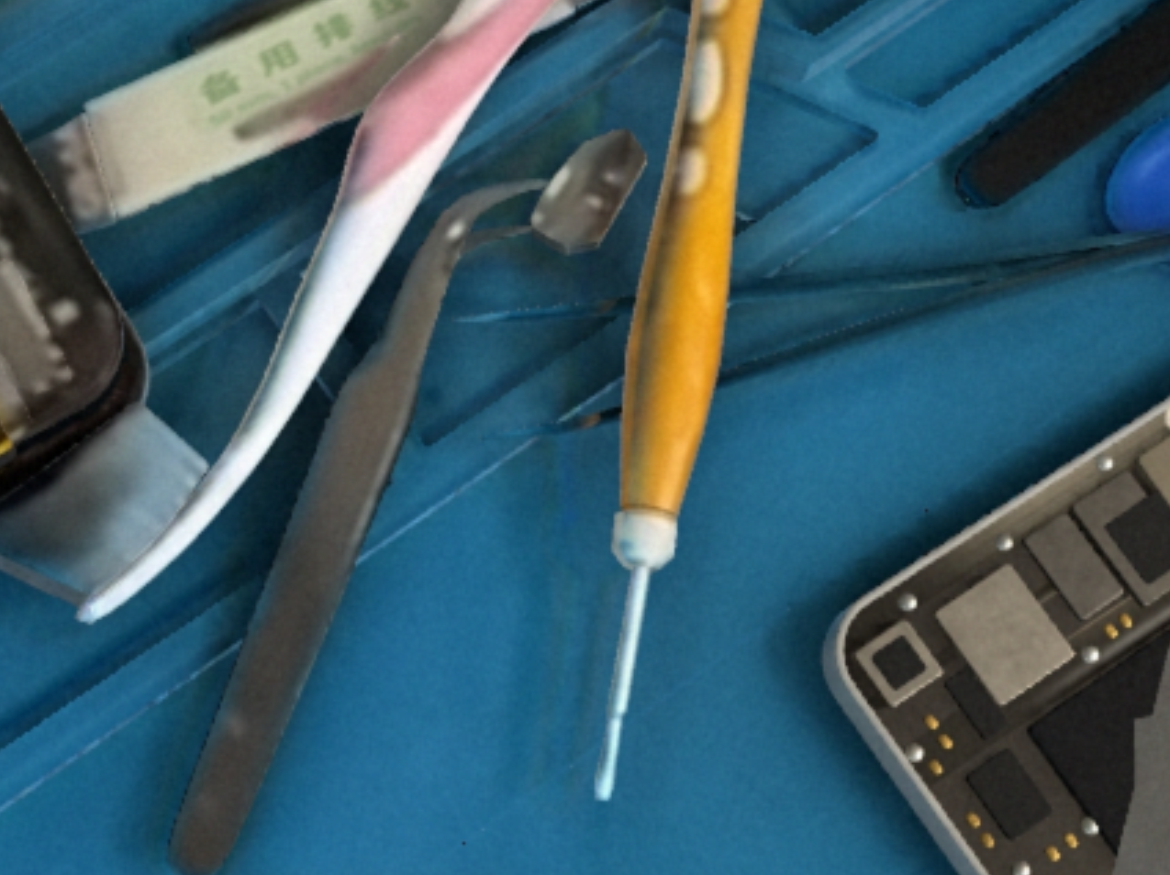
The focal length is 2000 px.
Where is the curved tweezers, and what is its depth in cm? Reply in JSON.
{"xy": [216, 813], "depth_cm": 24.7}
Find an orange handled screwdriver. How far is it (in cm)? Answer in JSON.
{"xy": [717, 50], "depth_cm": 26.0}
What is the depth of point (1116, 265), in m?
0.269
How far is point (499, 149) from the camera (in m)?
0.275
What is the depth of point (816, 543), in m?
0.266
